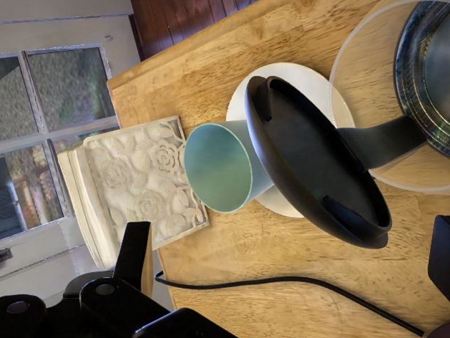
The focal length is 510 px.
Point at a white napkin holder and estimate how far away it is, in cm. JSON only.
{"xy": [179, 220], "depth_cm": 67.5}
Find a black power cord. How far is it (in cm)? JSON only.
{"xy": [393, 318], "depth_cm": 52.9}
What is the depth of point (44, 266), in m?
1.73
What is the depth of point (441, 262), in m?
0.15
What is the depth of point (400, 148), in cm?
38.6
